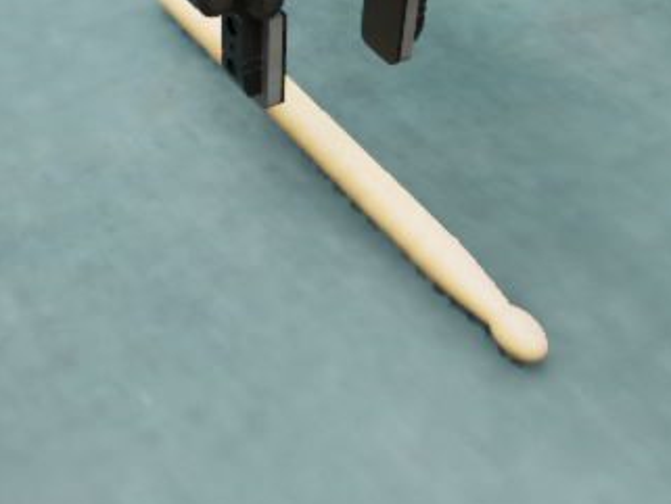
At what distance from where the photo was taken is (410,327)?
1.350ft

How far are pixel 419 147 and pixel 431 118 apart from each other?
0.019 metres

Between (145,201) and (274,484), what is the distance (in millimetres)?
127

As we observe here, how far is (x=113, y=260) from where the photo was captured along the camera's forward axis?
42.6 centimetres

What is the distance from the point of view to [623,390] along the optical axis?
0.398 metres

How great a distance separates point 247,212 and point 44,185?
72 millimetres

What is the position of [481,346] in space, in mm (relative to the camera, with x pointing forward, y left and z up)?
(407, -46, -30)

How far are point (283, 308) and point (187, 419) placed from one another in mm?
53

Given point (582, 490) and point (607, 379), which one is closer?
point (582, 490)

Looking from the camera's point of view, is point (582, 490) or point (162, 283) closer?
point (582, 490)

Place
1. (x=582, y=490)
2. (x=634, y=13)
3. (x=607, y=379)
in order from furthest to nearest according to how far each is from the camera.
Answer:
(x=634, y=13) > (x=607, y=379) > (x=582, y=490)

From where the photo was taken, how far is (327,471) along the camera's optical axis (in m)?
0.369

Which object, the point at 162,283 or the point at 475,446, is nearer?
the point at 475,446

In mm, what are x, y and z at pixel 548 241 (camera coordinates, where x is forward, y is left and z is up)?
(445, -74, 4)

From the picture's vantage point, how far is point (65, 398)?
383mm

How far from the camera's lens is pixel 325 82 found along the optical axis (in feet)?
1.655

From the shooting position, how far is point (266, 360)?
0.398 meters

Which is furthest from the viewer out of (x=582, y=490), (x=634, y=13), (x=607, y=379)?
(x=634, y=13)

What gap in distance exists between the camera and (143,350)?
0.398 meters

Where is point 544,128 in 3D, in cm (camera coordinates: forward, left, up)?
(49.2, -8.1, 4.8)

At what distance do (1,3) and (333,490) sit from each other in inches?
10.85

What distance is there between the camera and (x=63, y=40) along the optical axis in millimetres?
515

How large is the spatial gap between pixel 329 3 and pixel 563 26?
101 millimetres
